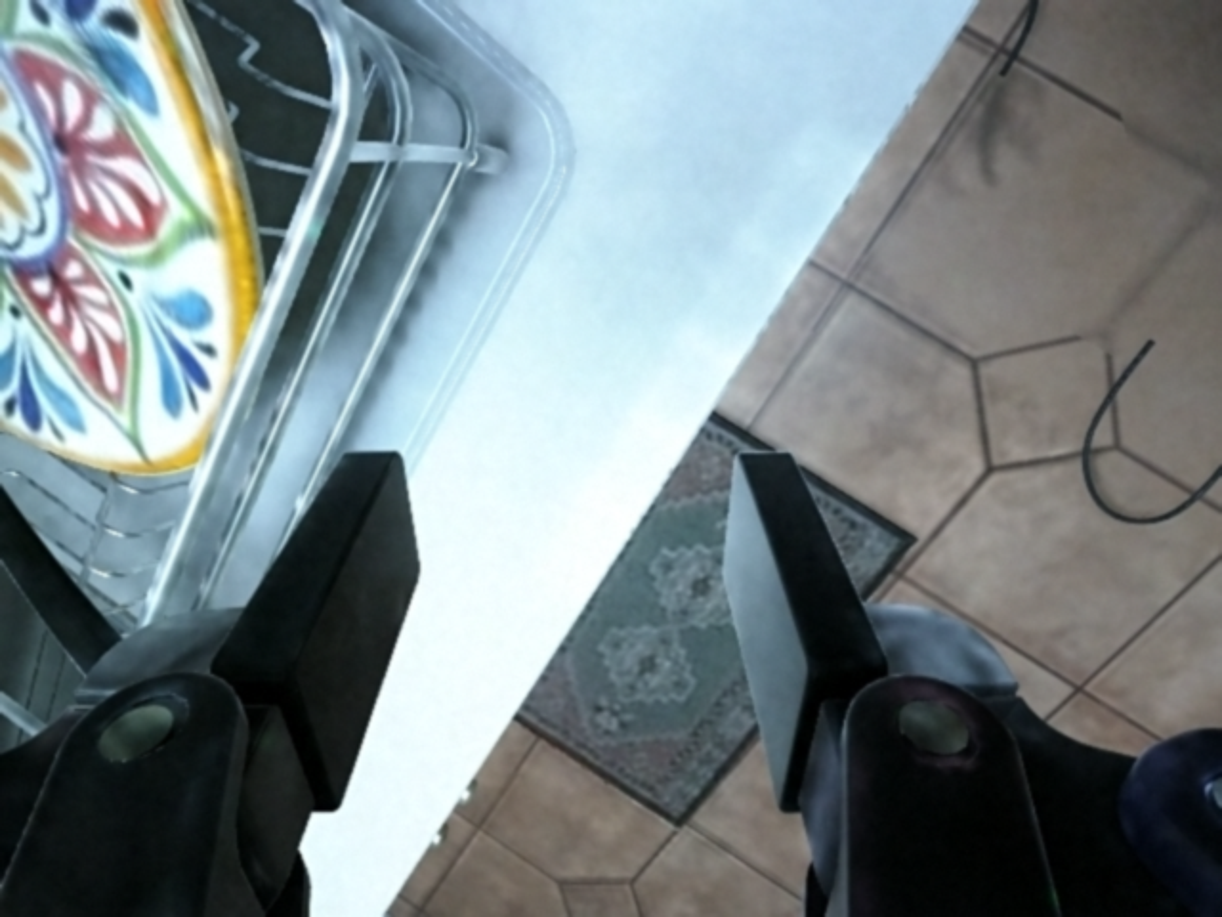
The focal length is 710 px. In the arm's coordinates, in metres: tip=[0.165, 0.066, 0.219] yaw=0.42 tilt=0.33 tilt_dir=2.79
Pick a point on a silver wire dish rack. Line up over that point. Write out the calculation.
Silver wire dish rack: pixel (352, 81)
Going straight down, the gripper lands at: (712, 332)
Error right in the image ≈ -0.063 m
Error up in the image ≈ 0.067 m
Image right, in the arm's axes = (cos(yaw), sin(yaw)) = (cos(0.42), sin(0.42)) = (0.913, 0.408)
Image up, in the arm's axes = (-sin(yaw), cos(yaw)) = (-0.408, 0.913)
Move = error right × image right + error up × image up = -0.063 × (0.913, 0.408) + 0.067 × (-0.408, 0.913) = (-0.085, 0.035) m
Target = tip + move = (0.165, 0.066) + (-0.085, 0.035) = (0.080, 0.101) m
Length of the move = √((-0.085)² + 0.035²) = 0.092 m
Lined up before the move (within 0.02 m)? 0.092 ≥ 0.02, so no
